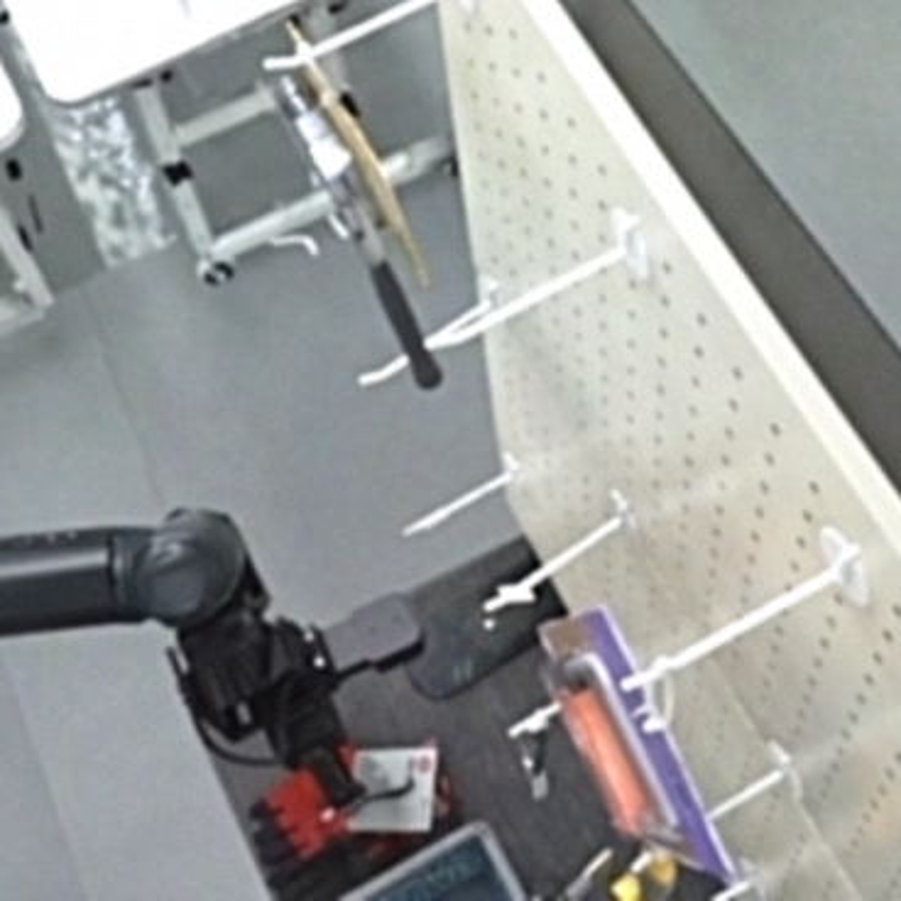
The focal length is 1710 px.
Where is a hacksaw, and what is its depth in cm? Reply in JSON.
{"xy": [623, 782], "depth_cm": 90.3}
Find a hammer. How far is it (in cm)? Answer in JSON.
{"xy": [341, 162], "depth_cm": 86.0}
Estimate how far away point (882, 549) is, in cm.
63.4
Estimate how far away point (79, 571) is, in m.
1.286
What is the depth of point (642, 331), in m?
0.815
